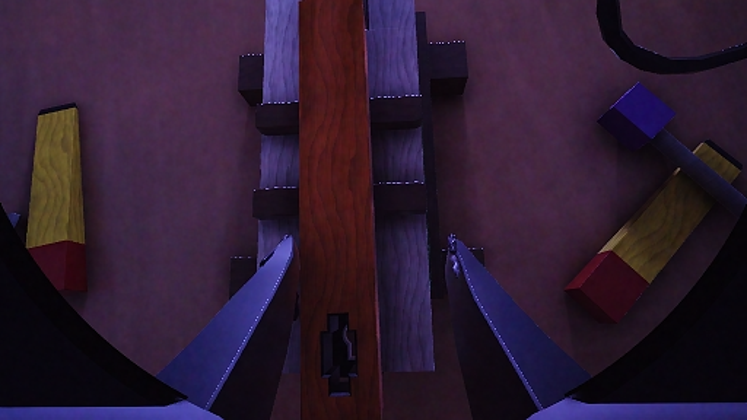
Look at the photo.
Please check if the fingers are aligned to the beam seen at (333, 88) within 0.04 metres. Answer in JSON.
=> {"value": true}
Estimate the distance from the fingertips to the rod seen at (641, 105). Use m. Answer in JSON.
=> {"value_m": 0.208}
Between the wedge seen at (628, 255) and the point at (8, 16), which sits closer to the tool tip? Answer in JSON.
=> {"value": "wedge seen at (628, 255)"}
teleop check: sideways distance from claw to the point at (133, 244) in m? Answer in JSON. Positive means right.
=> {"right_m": -0.151}
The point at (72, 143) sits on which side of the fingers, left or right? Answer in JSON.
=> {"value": "left"}
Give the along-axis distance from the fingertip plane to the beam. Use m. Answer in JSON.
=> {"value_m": 0.065}
